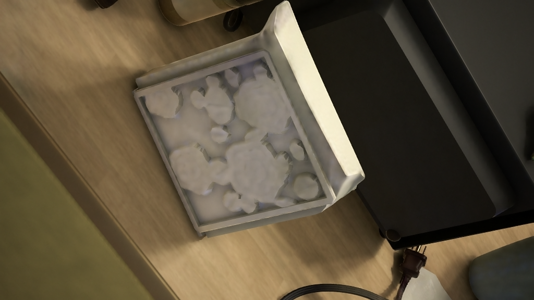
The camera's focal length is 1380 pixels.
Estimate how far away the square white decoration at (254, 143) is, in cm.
117.3
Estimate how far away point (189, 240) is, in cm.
122.1
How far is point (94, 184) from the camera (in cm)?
114.9
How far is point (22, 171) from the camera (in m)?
1.165
